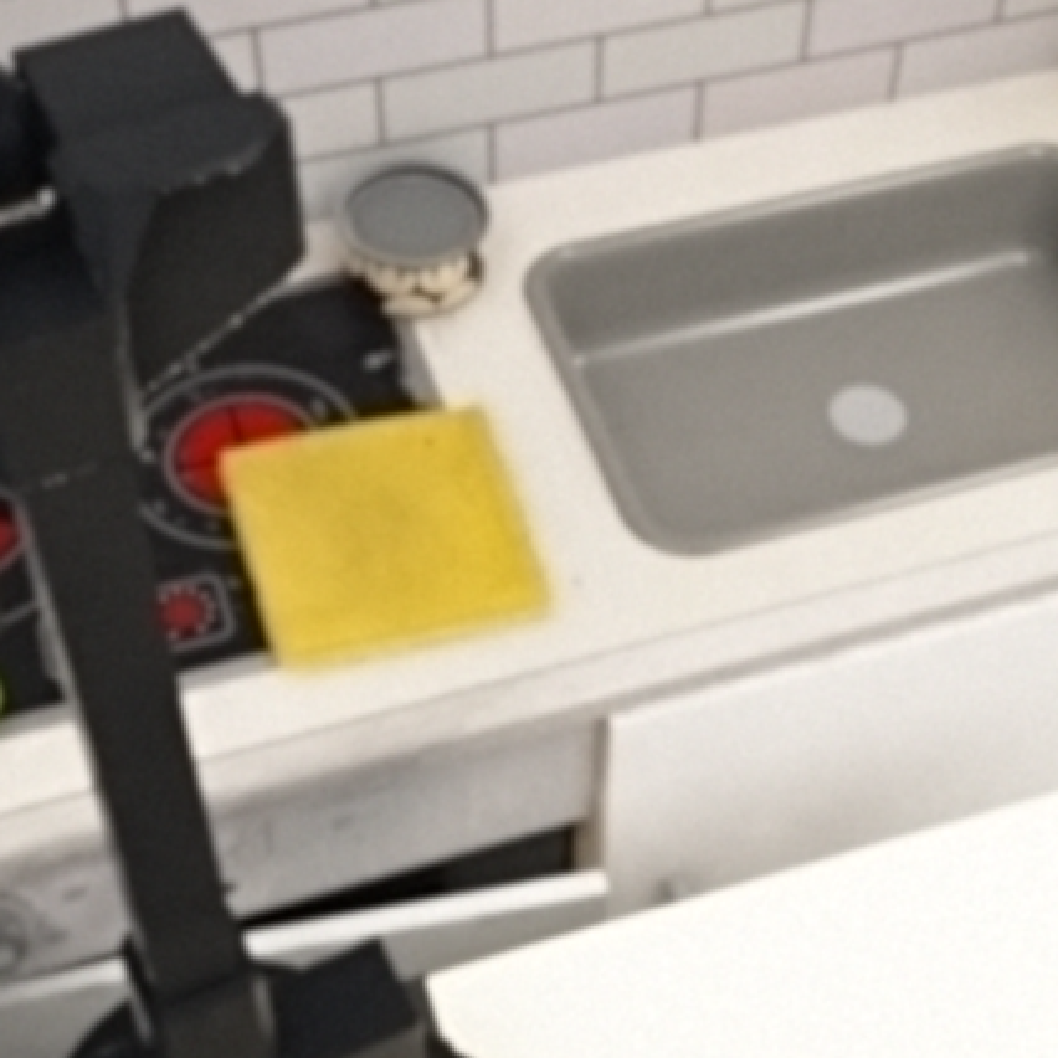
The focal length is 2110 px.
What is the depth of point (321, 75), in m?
0.895
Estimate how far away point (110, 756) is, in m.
0.425
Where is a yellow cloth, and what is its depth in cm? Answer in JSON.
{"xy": [388, 557], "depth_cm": 82.5}
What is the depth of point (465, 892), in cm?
127.7
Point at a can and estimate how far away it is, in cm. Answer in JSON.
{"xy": [386, 247], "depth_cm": 90.2}
